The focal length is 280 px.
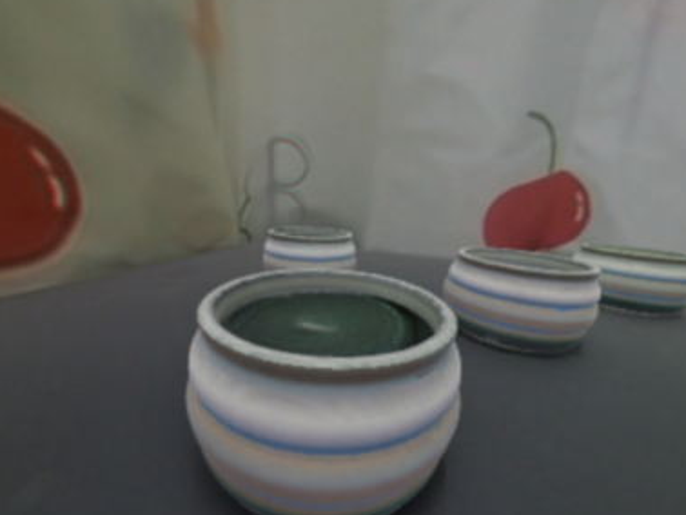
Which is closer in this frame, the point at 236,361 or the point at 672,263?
the point at 236,361

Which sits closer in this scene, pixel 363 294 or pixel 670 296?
pixel 363 294

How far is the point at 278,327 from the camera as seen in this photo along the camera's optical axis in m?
0.06

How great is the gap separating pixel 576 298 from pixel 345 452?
4.56 inches

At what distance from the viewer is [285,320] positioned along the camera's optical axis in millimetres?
67

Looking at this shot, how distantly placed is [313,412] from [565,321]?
117 millimetres

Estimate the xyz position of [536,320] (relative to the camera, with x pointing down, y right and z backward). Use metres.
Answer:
(0.025, 0.077, -0.111)

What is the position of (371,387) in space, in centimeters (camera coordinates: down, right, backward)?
(1.9, 0.4, -3.9)

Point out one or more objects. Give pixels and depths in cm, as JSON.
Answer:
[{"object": "round white pot", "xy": [340, 405], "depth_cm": 3.8}]

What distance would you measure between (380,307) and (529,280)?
7.2cm

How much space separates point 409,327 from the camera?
0.07 metres

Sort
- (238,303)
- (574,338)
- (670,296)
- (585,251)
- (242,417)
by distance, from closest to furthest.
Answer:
(242,417)
(238,303)
(574,338)
(670,296)
(585,251)

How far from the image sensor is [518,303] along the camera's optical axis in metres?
0.11

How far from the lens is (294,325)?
0.06m

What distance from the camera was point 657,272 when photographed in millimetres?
169

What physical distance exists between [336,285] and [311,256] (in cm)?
7.6

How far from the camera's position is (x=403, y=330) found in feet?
0.21

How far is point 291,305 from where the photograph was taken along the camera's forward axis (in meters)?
0.08
